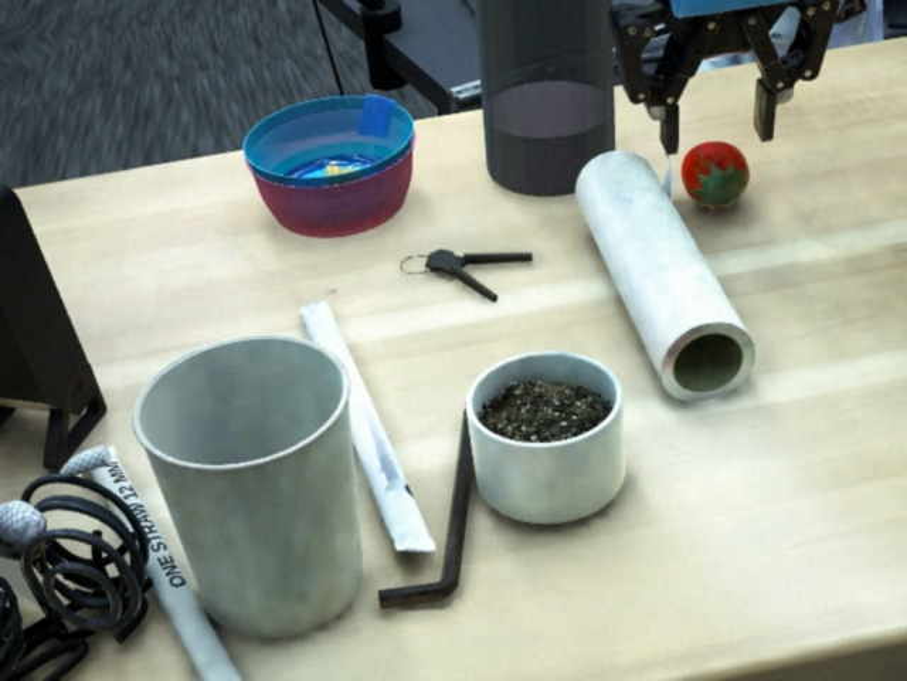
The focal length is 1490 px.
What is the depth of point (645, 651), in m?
0.684
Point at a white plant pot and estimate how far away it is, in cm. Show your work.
Position in the image: (527, 430)
Edge pixels: (543, 351), (548, 523)
Size in the image = sqrt((548 - 543)**2 + (523 - 351)**2) = 172 px
Real size ~ 9.3 cm
Distance from the camera = focal length * real size / size in the image = 1490 * 9.3 / 172 = 80.6 cm
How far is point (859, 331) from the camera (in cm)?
86.8
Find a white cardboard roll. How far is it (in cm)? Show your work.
Position in the image: (678, 309)
Edge pixels: (620, 294), (702, 255)
Size in the image = sqrt((702 - 620)**2 + (294 - 255)**2) = 91 px
Real size ~ 5.3 cm
Distance from the camera = focal length * real size / size in the image = 1490 * 5.3 / 91 = 86.8 cm
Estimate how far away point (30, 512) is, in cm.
68.6
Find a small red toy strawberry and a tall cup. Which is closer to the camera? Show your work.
Small red toy strawberry: at (713, 182), depth ~ 97.2 cm
Tall cup: at (288, 507), depth ~ 66.2 cm
Depths: 66.2 < 97.2
Answer: tall cup
